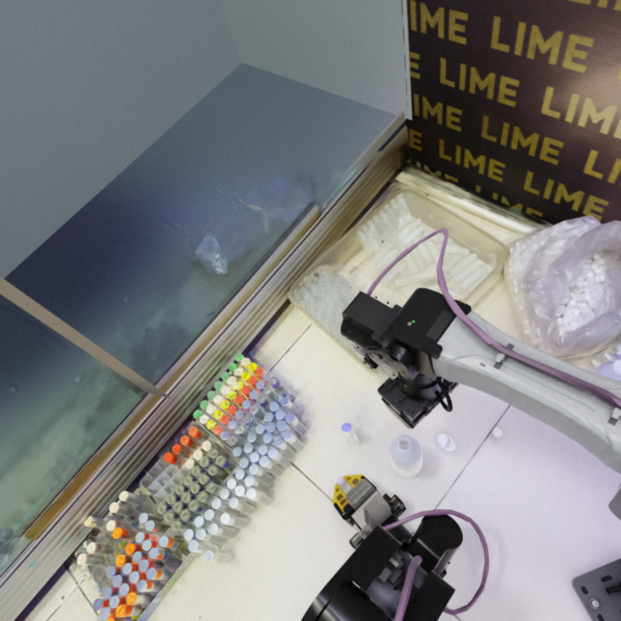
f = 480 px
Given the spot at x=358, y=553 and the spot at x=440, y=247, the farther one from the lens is the spot at x=440, y=247.
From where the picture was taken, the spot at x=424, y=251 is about 1010 mm away.
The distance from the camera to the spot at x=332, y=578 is 436 mm.
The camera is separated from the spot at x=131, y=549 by 775 mm.
